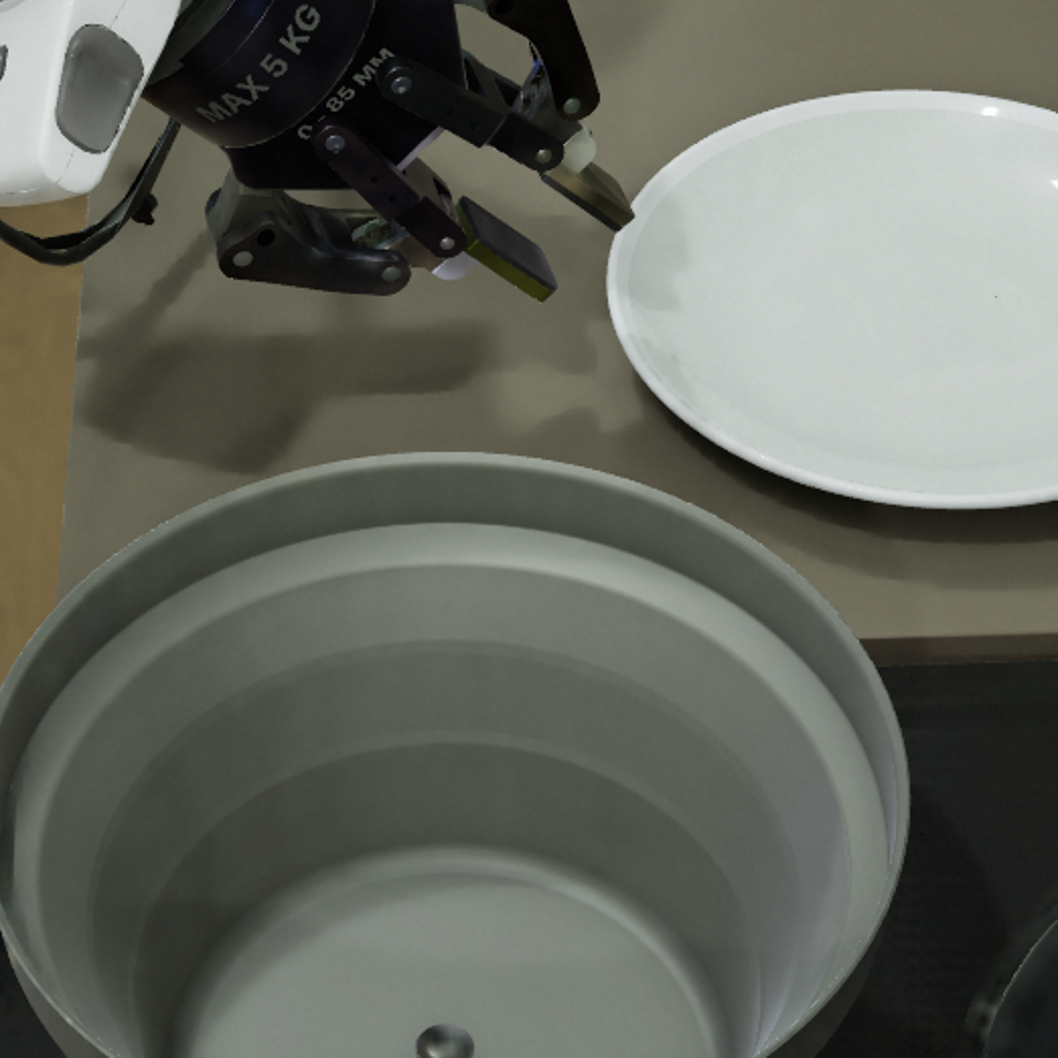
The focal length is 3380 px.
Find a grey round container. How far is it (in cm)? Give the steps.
Location: (272, 710)
Edge pixels: (440, 452), (440, 1023)
Apparent size = 1023 - 452 = 571 px
True size ≈ 14.8 cm
Distance from the camera = focal length * true size / apparent size = 3380 * 14.8 / 571 = 87.6 cm
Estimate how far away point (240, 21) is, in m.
0.907
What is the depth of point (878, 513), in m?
1.023
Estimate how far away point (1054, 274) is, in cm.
109.3
